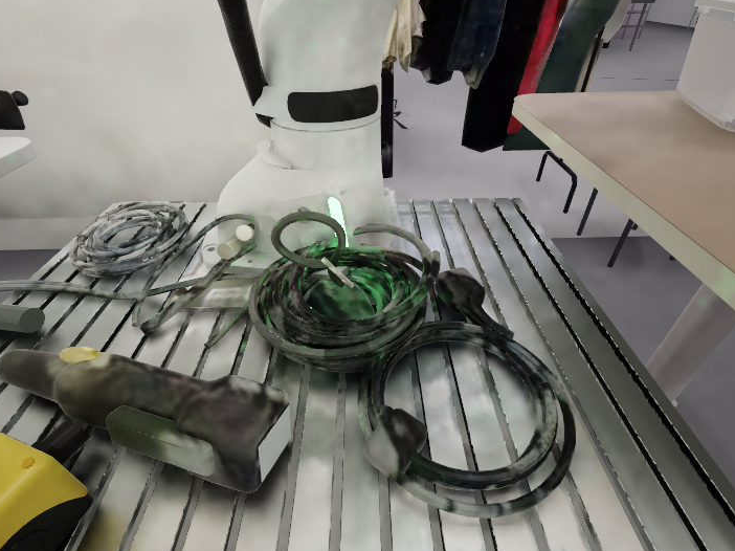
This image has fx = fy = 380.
closer one (the coiled cables @ column 269, row 334, the spot at column 561, row 138)	The coiled cables @ column 269, row 334.
the spot at column 319, row 513 camera depth	23 centimeters.
the coiled cables @ column 269, row 334 to the spot at column 561, row 138 dist	34 centimeters.
depth to the spot at column 363, row 145	36 centimeters.
the spot at column 243, row 447/the spot at column 87, row 316 farther from lens	The spot at column 87, row 316.
depth to the spot at column 249, row 532	22 centimeters.
